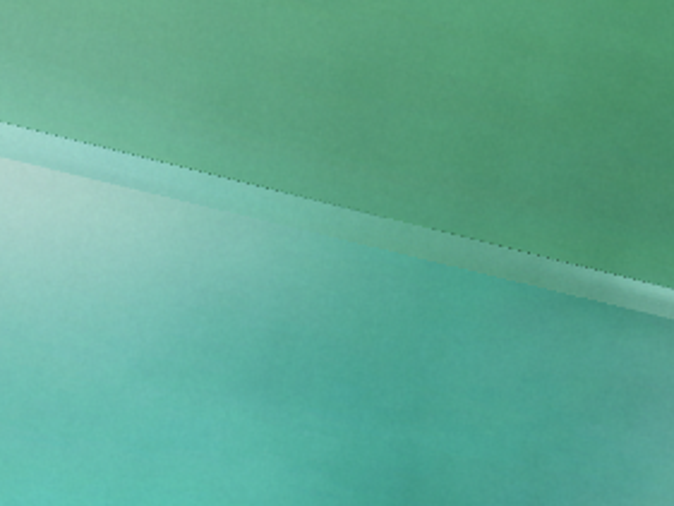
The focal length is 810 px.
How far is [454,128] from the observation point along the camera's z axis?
14.5 cm

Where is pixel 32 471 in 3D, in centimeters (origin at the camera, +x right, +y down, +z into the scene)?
(-6.3, 4.5, 16.2)

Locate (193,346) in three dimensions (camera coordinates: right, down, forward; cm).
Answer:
(-2.8, 1.8, 15.5)

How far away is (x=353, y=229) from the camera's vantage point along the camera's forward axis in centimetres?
14.9

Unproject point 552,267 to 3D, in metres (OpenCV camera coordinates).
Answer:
(0.040, 0.003, 0.157)

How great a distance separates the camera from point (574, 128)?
0.147 m

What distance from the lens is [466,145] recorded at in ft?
0.479

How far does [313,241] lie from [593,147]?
52 mm

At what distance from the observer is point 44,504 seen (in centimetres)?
16.5

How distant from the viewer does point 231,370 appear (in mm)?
158

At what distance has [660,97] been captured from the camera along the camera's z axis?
0.147 meters

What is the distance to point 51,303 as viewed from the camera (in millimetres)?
148

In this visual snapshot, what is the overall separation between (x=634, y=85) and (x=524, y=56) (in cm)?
2.0

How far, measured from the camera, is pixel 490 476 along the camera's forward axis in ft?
0.575

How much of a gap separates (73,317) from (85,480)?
0.038m

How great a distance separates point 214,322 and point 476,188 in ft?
0.178

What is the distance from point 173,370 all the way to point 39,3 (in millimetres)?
70

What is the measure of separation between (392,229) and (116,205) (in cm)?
5.0
